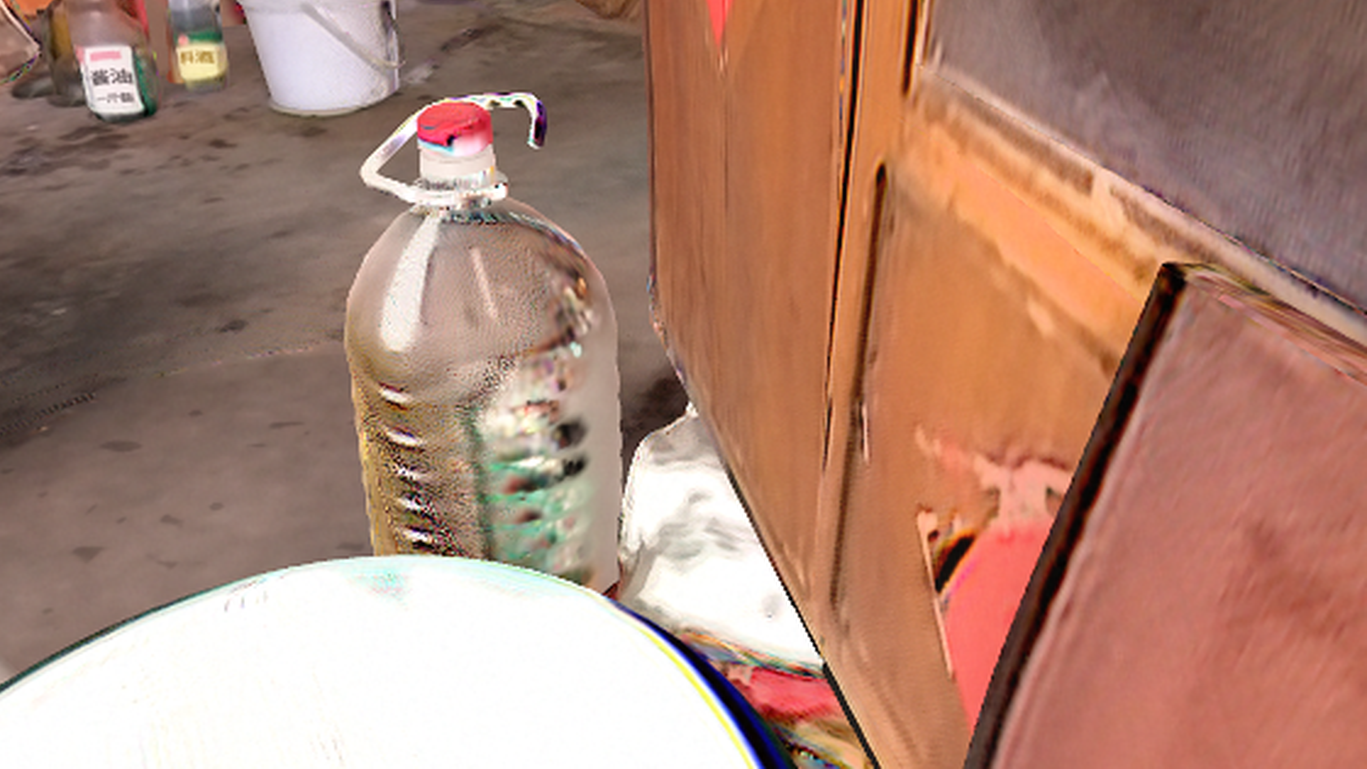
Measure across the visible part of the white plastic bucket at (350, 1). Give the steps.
Real size ≈ 21.7 cm
Edges: (251, 36), (395, 20)
Apparent size = √((395 - 251)² + (36 - 20)²) = 145 px
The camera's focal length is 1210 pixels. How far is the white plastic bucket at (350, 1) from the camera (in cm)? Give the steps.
Distance from the camera = focal length × real size / apparent size = 1210 × 21.7 / 145 = 181.1 cm
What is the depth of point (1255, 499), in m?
0.200
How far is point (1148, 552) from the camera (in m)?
0.224
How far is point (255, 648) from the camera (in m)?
0.598
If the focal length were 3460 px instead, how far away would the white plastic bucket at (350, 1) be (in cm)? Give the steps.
Distance from the camera = focal length × real size / apparent size = 3460 × 21.7 / 145 = 517.8 cm
